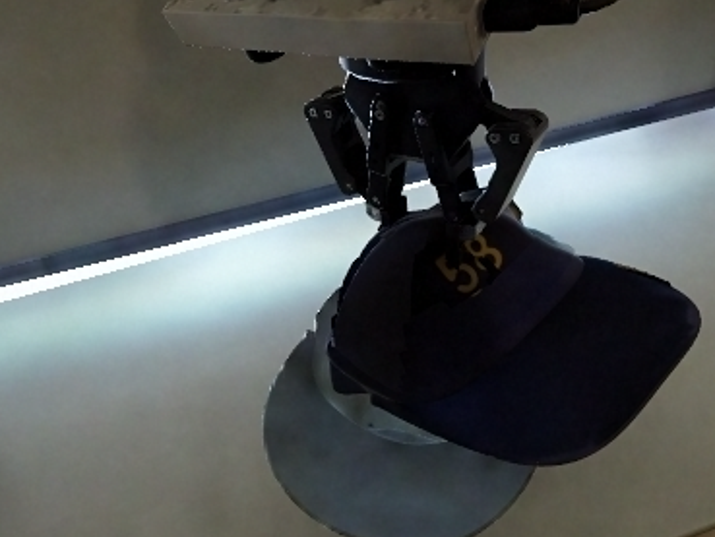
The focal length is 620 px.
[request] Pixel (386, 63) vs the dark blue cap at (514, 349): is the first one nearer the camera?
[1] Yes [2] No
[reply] [1]
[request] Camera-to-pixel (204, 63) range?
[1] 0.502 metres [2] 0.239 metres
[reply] [1]
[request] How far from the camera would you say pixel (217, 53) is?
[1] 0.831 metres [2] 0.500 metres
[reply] [2]
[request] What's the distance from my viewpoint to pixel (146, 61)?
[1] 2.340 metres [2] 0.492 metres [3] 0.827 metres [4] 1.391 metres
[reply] [2]
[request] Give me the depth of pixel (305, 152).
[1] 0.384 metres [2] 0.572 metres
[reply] [2]
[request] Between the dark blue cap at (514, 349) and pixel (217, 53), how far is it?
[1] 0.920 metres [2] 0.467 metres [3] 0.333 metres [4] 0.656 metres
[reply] [3]
